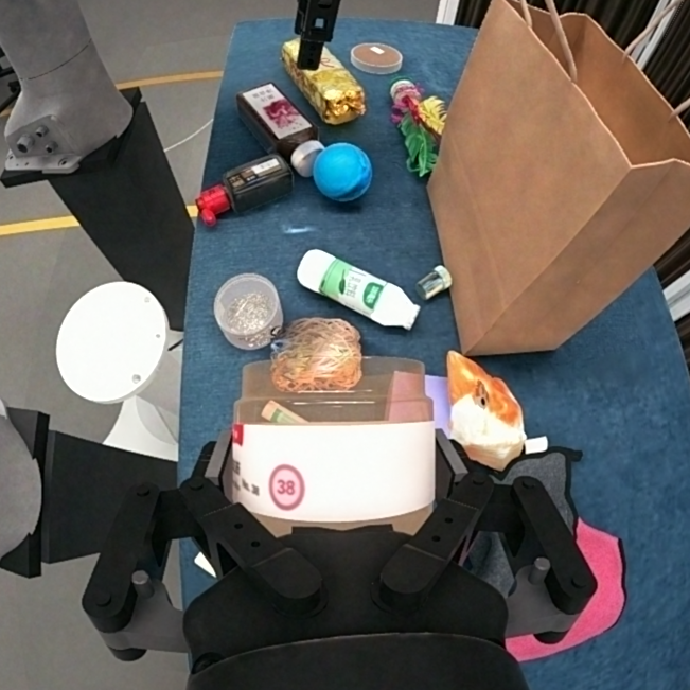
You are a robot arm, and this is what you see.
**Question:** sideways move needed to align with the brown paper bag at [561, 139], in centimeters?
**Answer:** right by 13.5cm

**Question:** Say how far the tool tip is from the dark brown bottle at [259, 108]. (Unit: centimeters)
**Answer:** 43.1cm

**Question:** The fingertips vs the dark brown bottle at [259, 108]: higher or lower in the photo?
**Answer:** lower

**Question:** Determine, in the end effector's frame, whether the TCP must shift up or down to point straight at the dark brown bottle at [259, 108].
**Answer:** up

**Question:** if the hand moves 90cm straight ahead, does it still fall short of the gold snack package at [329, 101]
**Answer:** no

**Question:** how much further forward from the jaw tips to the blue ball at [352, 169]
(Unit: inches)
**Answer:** 10.3in

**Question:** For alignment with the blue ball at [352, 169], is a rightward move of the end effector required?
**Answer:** yes

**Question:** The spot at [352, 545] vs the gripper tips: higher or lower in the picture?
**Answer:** lower

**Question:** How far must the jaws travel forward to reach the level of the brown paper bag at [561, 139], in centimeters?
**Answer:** 4.7cm

